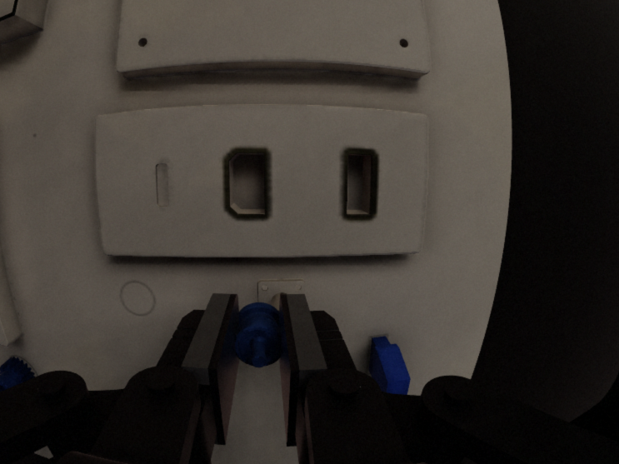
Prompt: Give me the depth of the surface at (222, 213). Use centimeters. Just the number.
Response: 10.0

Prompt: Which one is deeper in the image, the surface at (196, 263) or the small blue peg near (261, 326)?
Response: surface at (196, 263)

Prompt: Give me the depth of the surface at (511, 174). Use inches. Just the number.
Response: 5.1

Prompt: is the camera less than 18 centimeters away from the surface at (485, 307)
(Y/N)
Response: Y.

